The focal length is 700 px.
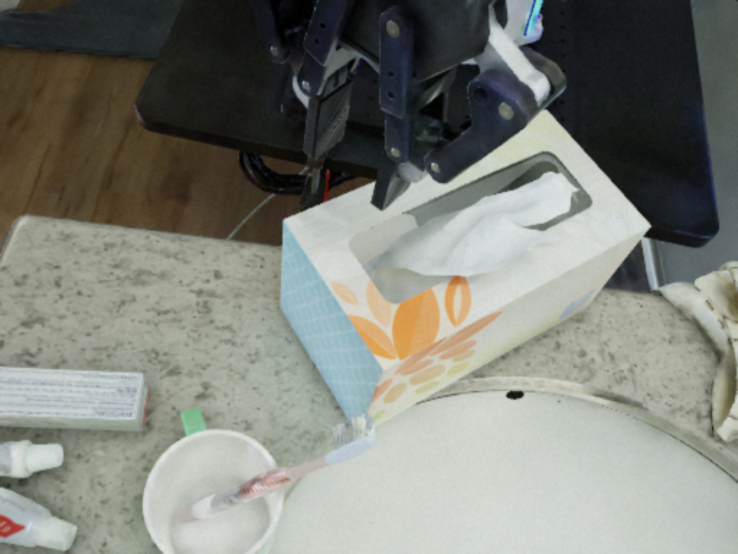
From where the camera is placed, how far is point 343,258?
44.1 cm

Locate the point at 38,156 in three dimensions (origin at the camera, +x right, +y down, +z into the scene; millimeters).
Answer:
(-768, -280, 1634)

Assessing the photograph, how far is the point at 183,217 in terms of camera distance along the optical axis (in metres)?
1.602

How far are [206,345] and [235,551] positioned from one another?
151 millimetres

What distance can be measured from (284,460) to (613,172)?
46.6 cm

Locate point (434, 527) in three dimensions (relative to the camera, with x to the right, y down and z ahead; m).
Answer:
(0.056, 0.212, 0.596)

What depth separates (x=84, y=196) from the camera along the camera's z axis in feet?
5.229

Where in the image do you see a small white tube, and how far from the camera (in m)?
(18, 466), 0.445 m

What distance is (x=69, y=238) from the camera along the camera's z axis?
1.836 ft

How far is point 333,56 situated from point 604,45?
2.198 ft

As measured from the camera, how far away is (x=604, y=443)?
606 millimetres

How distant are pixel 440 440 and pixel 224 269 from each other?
9.14 inches

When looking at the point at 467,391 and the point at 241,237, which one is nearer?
the point at 467,391

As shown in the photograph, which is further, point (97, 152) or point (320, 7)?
point (97, 152)

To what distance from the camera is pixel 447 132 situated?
0.281 m

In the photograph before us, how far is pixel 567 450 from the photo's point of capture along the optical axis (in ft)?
2.015

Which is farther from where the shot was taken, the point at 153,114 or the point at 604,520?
the point at 153,114

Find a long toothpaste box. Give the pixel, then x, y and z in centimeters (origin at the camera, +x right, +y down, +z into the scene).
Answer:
(38, 396), at (-21.7, 7.8, 46.1)

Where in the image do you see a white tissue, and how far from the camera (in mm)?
(496,222), 439 mm

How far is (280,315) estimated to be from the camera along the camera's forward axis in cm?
55.0

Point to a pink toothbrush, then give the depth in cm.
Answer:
(358,439), 34.1 cm
